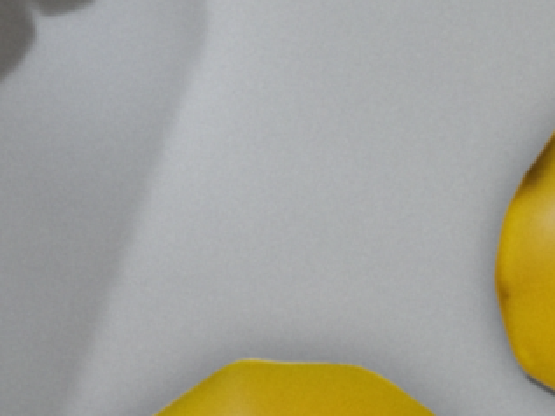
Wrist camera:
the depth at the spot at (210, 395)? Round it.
3 in
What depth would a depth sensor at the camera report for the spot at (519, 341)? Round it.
4 in
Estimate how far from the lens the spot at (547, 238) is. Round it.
4 in
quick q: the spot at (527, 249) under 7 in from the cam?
yes
